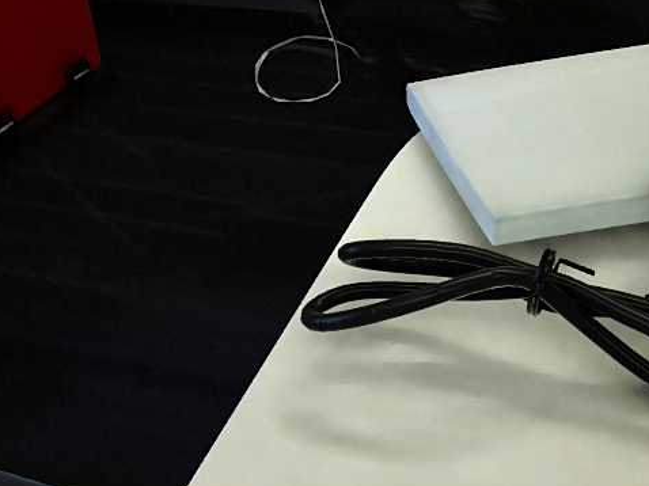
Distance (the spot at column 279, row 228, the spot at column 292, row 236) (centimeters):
4
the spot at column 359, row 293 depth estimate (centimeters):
23
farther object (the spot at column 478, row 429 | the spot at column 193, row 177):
spot at column 193, row 177
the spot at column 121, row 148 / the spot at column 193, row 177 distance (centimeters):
22
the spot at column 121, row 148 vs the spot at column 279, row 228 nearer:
spot at column 279, row 228
